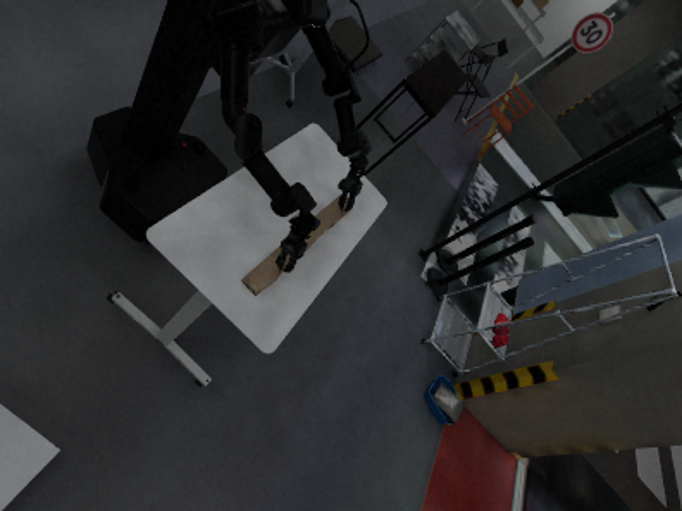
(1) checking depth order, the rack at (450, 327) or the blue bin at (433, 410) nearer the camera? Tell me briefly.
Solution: The blue bin.
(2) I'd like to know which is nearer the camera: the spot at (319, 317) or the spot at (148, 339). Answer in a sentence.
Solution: It's the spot at (148, 339).
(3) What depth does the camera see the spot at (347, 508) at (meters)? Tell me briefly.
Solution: Depth: 2.2 meters.
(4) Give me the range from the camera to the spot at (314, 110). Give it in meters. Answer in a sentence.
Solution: The depth is 3.6 meters.
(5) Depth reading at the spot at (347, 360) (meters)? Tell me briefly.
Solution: 2.6 meters, roughly.
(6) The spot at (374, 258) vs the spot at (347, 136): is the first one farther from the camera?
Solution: Yes.
